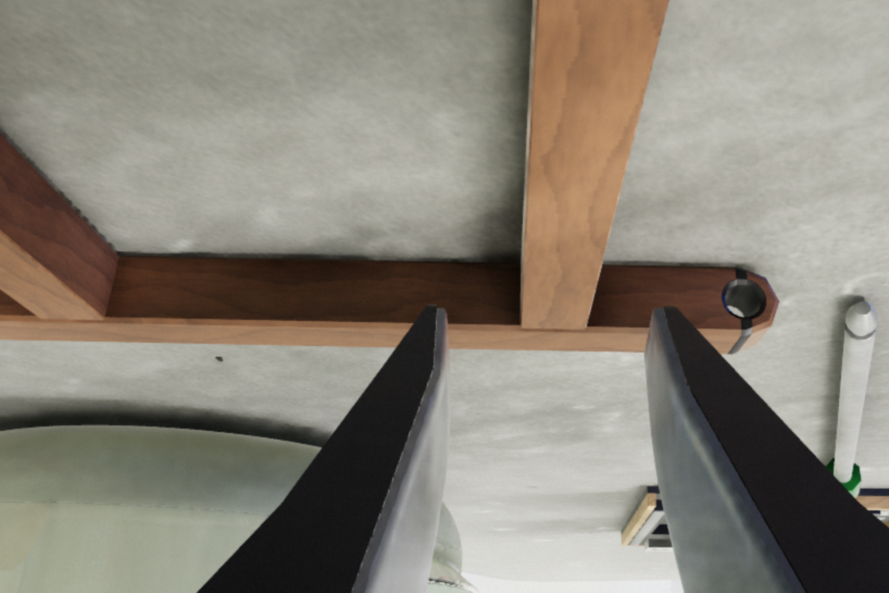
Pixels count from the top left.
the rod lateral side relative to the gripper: right
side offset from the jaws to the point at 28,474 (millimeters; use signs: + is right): -166
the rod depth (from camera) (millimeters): 194
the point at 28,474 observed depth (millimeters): 278
